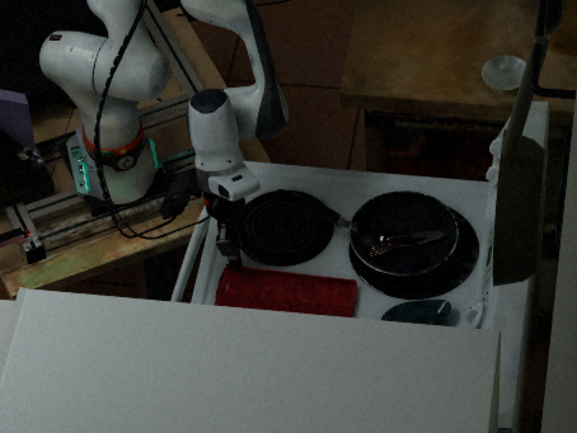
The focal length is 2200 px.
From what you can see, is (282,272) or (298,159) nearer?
(282,272)

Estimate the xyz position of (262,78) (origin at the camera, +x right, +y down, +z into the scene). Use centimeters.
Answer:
(-4.8, -25.6, 407.2)

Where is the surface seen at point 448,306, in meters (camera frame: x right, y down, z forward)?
(0.295, 0.167, 4.083)

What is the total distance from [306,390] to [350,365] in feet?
0.239

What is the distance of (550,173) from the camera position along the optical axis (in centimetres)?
468.2

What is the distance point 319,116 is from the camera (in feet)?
18.721

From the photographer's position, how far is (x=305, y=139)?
18.556 feet

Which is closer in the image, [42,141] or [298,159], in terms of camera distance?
[42,141]

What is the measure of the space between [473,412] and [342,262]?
122.7 cm

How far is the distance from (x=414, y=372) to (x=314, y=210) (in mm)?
1182

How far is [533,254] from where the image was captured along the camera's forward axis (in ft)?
10.184

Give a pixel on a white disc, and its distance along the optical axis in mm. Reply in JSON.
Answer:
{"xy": [502, 69], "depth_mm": 4502}

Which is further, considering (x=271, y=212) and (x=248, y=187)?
(x=271, y=212)

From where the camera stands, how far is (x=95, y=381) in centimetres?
305.6

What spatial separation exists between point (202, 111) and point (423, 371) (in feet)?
3.556

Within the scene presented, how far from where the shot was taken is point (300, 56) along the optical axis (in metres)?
5.852

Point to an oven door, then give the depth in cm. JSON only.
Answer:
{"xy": [181, 281], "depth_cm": 426.7}

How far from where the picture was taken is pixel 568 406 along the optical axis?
2.414 meters

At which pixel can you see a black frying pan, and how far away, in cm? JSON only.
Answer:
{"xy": [402, 213], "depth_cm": 424.7}

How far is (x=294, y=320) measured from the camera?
3.108 metres
